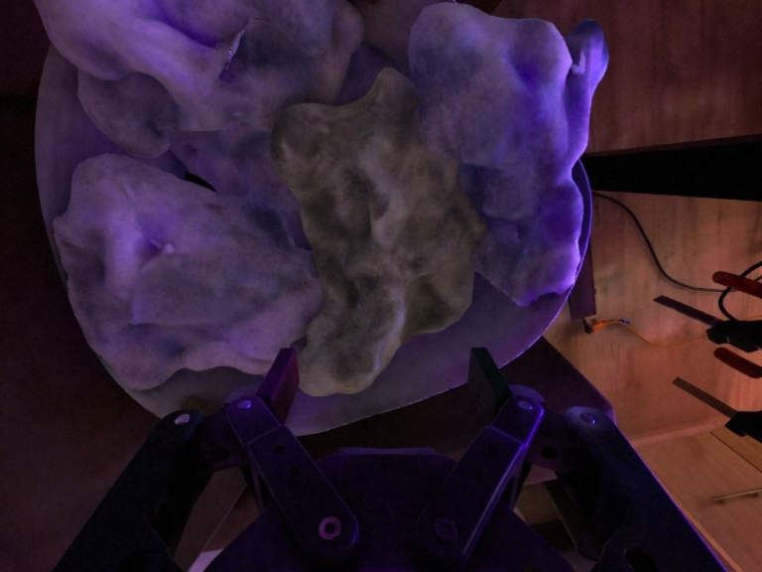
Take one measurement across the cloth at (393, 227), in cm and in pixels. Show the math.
True span: about 15.3 cm
Endpoints: (307, 238), (480, 216)
Span in the image = sqrt((480 - 307)^2 + (238 - 216)^2) = 174 px
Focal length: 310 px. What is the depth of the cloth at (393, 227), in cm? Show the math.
Depth = focal length * true span / span in the image = 310 * 15.3 / 174 = 27.3 cm
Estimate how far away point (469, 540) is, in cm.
6.7
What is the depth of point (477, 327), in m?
0.32
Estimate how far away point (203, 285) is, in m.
0.27
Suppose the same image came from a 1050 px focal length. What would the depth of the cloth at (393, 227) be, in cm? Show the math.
Depth = focal length * true span / span in the image = 1050 * 15.3 / 174 = 92.3 cm
